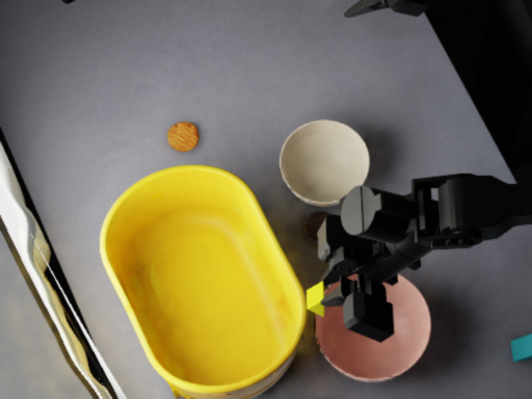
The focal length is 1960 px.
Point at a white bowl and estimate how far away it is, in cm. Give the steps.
Position in the image: (336, 162)
Endpoints: (290, 188), (358, 134)
Size in the image = sqrt((358 - 290)**2 + (188 - 134)**2) = 87 px
Actual size ~ 11.6 cm
Depth = focal length * actual size / size in the image = 1960 * 11.6 / 87 = 261.3 cm
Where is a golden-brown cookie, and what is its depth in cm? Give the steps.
Position in the image: (179, 139)
Endpoints: (167, 136), (199, 136)
Size in the image = 199 - 167 = 32 px
Actual size ~ 4.3 cm
Depth = focal length * actual size / size in the image = 1960 * 4.3 / 32 = 263.4 cm
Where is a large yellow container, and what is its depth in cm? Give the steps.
Position in the image: (216, 262)
Endpoints: (151, 174), (260, 393)
Size in the image = sqrt((260 - 151)**2 + (393 - 174)**2) = 245 px
Actual size ~ 31.0 cm
Depth = focal length * actual size / size in the image = 1960 * 31.0 / 245 = 248.0 cm
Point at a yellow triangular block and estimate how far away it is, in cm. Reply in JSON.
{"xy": [313, 304], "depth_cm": 237.9}
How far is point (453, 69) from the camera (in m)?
2.687
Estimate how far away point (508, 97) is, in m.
2.988
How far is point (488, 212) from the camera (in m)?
2.181
